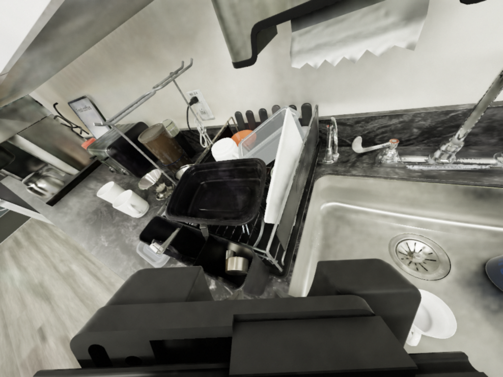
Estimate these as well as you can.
Operator: how should u move the fingers to reach the paper towel at x=347, y=35 (side, height, depth)
Robot: right 0.134 m, then up 0.267 m, then forward 0.176 m
Operator: How much lateral travel brings the tool tip in line with the black tray at x=198, y=194?
Robot: left 0.138 m
Operator: In the tool frame, what's the up-or-down component of the offset to point x=393, y=28 from the tool axis?
Robot: up 0.262 m
Operator: How far should I advance the hand so its fingertips are level with the black tray at x=198, y=194?
Robot: about 0.285 m
